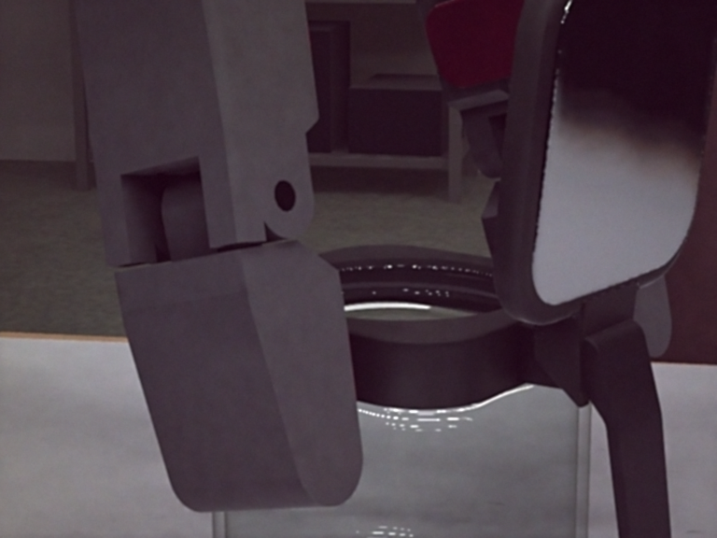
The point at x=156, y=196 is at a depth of 0.32m.
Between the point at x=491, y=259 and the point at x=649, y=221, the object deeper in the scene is the point at x=491, y=259.
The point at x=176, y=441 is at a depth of 0.32m.
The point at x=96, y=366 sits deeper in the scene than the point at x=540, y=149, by 0.29m.
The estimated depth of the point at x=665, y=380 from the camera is 0.57m.
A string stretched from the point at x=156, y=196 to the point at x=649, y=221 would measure 0.10m.
